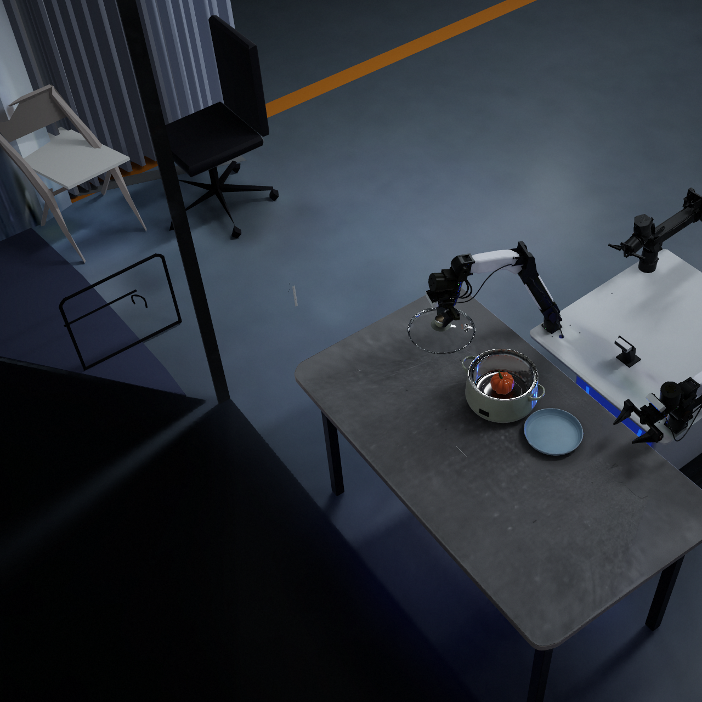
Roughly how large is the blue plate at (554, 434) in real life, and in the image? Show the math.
Physical span ~ 19.6 cm
Opposite edges: (523, 431), (582, 431)
Span in pixels = 582 - 523 = 59 px
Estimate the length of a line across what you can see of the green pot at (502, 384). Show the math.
Physical span ~ 25.6 cm
Opposite edges: (465, 395), (538, 375)
Span in pixels = sqrt((538 - 465)**2 + (395 - 375)**2) = 76 px
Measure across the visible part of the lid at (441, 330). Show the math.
Physical span ~ 23.8 cm
Opposite edges: (407, 327), (474, 334)
Span in pixels = sqrt((474 - 407)**2 + (334 - 327)**2) = 67 px
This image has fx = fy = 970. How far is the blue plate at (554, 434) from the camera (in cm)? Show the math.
Distance = focal length * physical span / span in pixels = 970 * 19.6 / 59 = 322.2 cm
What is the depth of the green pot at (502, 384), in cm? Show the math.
Distance = focal length * physical span / span in pixels = 970 * 25.6 / 76 = 326.7 cm
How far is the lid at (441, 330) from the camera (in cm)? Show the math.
Distance = focal length * physical span / span in pixels = 970 * 23.8 / 67 = 344.6 cm
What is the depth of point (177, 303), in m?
4.953
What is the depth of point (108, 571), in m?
3.903
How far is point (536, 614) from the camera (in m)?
2.842
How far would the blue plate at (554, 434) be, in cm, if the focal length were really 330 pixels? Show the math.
Distance = focal length * physical span / span in pixels = 330 * 19.6 / 59 = 109.6 cm
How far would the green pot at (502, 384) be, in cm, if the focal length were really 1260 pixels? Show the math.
Distance = focal length * physical span / span in pixels = 1260 * 25.6 / 76 = 424.4 cm
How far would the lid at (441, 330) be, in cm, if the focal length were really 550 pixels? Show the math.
Distance = focal length * physical span / span in pixels = 550 * 23.8 / 67 = 195.4 cm
